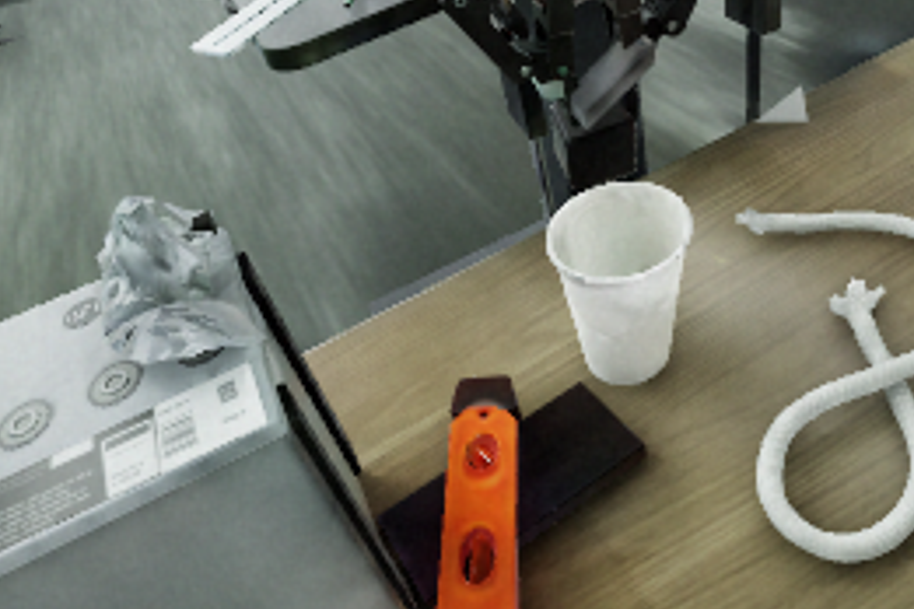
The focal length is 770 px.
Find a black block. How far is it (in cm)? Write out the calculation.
Pixel: (593, 439)
Opposite edges: (525, 418), (584, 500)
Apparent size = sqrt((584 - 525)^2 + (500 - 418)^2) = 101 px
Physical size ≈ 6.4 cm
Distance from the camera = focal length * physical size / apparent size = 770 * 6.4 / 101 = 48.8 cm
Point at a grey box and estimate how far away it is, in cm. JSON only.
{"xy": [173, 474], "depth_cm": 27.0}
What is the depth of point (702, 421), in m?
0.477
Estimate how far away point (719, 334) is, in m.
0.525
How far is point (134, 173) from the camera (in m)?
2.092
